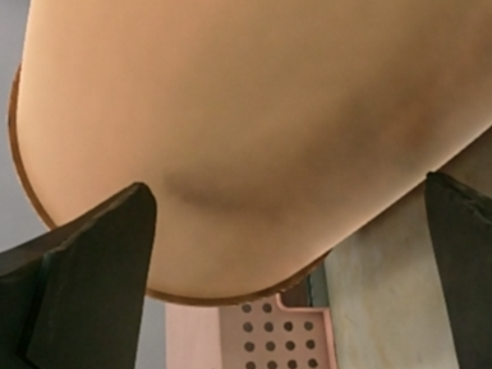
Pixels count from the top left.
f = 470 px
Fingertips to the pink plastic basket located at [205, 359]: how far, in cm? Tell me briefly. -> Around 26.9 cm to the pink plastic basket located at [205, 359].
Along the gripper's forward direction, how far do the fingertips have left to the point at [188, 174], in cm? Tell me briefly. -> 0.5 cm more.
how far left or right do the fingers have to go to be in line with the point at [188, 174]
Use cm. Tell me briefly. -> Just about 3.1 cm left.
